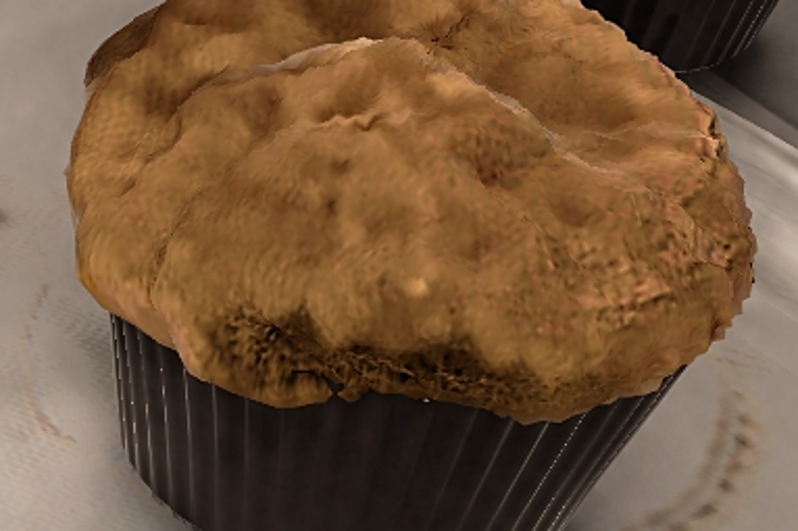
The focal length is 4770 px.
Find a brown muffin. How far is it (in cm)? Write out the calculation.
Pixel: (457, 253)
Opposite edges: (75, 229), (749, 229)
Size in the image = 749 - 75 = 674 px
Real size ≈ 7.1 cm
Depth = focal length × real size / size in the image = 4770 × 7.1 / 674 = 50.2 cm
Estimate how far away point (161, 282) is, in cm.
48.2
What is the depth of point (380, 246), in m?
0.48
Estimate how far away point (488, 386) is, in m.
0.48
